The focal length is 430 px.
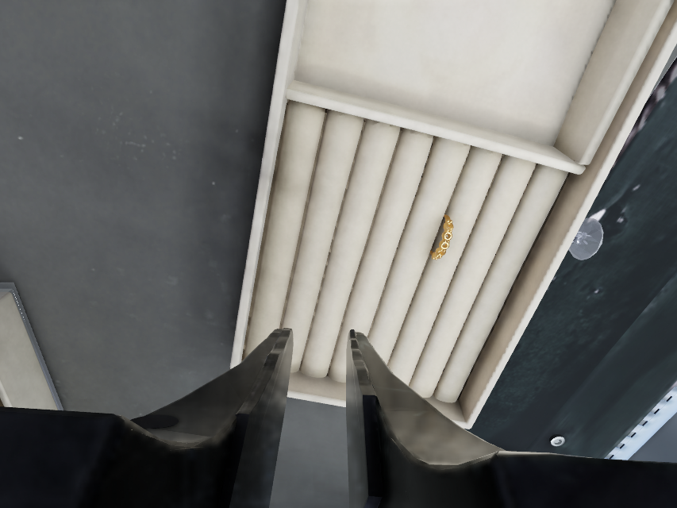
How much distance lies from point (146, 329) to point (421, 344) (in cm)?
15.3

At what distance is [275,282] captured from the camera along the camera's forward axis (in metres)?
0.207

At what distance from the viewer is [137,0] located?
6.59 inches

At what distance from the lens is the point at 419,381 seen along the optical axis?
0.236m

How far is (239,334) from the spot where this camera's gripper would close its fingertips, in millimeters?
79

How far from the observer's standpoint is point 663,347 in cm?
24.3

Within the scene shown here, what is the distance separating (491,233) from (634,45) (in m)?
0.085

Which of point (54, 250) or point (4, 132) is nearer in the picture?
point (4, 132)

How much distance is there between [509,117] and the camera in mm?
186

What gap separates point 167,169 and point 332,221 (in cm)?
8.2

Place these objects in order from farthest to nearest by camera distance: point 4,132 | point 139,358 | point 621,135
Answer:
1. point 139,358
2. point 4,132
3. point 621,135

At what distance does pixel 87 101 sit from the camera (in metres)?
0.184

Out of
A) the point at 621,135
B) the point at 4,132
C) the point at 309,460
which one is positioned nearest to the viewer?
the point at 621,135

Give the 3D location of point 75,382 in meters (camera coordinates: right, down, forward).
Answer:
(-0.161, 0.079, 0.256)

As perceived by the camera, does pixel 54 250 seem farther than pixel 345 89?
Yes

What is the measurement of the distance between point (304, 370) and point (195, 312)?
68 mm

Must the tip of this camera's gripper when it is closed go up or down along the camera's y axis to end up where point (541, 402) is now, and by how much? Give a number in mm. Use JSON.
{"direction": "down", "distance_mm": 67}

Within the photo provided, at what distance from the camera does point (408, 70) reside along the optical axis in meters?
0.176

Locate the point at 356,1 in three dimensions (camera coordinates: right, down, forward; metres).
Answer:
(0.007, -0.097, 0.165)

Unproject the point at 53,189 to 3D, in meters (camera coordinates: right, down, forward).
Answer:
(-0.138, -0.031, 0.201)

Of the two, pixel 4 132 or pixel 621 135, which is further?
pixel 4 132

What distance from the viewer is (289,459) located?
28.8 centimetres

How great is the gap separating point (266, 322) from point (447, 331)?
9.3 cm

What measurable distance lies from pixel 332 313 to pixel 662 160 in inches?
6.52

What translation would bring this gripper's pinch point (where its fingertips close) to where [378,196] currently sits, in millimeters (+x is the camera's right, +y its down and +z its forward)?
(25, -48, 53)

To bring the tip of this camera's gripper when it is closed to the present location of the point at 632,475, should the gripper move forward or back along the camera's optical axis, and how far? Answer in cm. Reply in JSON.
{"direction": "back", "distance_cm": 10.6}

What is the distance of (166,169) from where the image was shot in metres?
0.198
